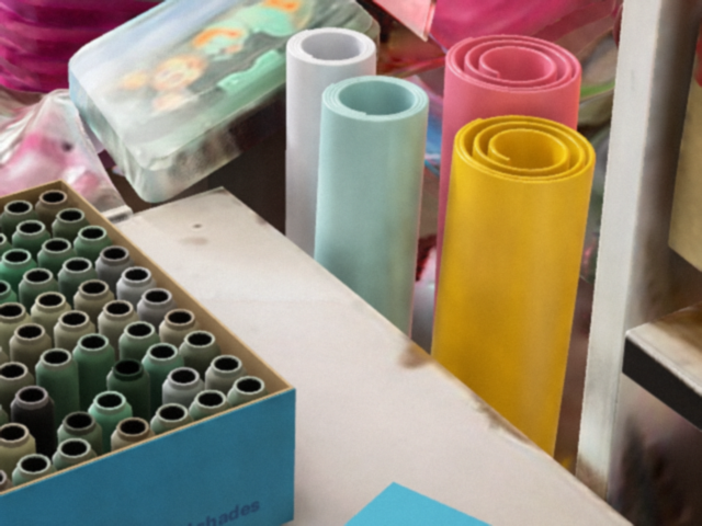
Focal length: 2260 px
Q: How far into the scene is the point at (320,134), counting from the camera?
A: approx. 104.1 cm
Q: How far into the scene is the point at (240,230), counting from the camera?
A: approx. 107.1 cm
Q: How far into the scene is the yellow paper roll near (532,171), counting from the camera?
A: approx. 99.4 cm
